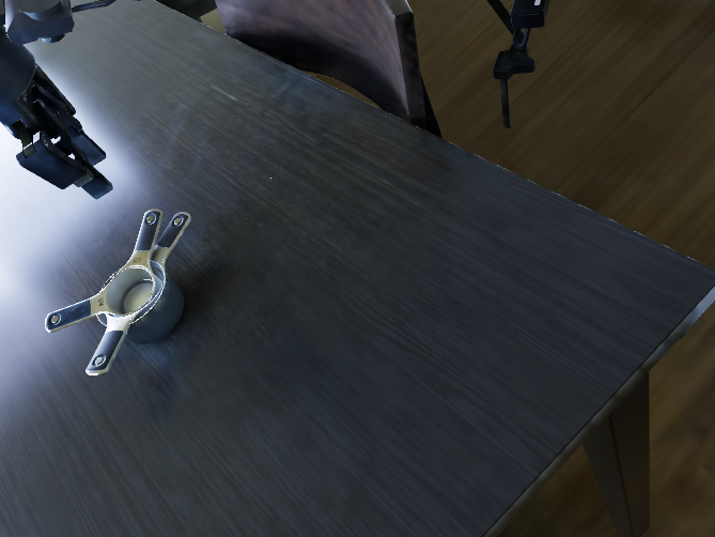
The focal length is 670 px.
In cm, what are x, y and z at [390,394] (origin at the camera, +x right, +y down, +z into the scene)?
(2.8, 10.8, 57.3)

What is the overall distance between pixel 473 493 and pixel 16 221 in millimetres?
762

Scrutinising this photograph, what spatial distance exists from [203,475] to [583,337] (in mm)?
347

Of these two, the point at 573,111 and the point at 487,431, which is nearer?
the point at 487,431

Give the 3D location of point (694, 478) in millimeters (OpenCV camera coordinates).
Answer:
(568, 356, 1155)

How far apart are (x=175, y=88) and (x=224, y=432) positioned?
0.590 meters

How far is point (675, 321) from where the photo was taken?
527 millimetres

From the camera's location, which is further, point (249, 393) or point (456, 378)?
point (249, 393)

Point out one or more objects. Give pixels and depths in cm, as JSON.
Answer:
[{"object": "silver measuring cup", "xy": [133, 280], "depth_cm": 72.6}]

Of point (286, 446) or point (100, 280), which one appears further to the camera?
point (100, 280)

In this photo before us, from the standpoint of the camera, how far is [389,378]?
58.2 cm

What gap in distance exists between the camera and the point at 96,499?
0.613m

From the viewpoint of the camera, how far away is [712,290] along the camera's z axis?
0.535m

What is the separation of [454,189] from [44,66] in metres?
0.901

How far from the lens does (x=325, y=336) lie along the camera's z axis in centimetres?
63.1

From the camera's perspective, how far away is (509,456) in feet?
1.669

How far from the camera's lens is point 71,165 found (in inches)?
22.02

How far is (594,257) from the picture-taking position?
0.583m
